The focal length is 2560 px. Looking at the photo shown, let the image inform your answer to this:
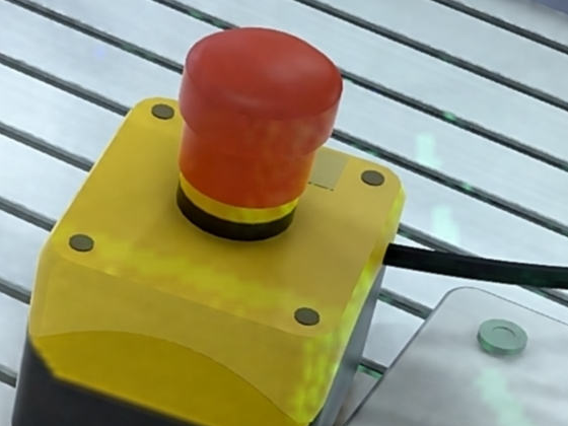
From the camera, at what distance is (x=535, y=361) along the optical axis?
0.659m

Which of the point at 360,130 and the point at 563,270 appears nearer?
the point at 563,270

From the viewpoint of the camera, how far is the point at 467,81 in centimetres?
79.5

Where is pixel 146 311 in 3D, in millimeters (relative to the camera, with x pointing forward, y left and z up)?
(594, 32, -23)

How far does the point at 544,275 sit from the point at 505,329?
3.5cm

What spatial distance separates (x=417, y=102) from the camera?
0.783 metres

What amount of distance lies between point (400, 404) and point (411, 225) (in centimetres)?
10.6

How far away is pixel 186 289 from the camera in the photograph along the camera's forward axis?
594mm

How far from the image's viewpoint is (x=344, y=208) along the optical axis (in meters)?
0.629

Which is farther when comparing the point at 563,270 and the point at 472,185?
the point at 472,185

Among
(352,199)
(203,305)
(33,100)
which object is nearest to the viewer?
(203,305)

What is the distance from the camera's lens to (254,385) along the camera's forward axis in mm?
597

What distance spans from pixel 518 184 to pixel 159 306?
0.635 feet

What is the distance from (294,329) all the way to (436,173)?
17.6 cm

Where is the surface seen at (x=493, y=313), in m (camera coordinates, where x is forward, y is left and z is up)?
(0.672, -0.055, -0.026)

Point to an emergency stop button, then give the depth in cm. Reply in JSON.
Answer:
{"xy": [261, 312], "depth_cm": 59.2}

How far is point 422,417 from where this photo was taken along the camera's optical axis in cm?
63.2

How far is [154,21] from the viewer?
2.595 feet
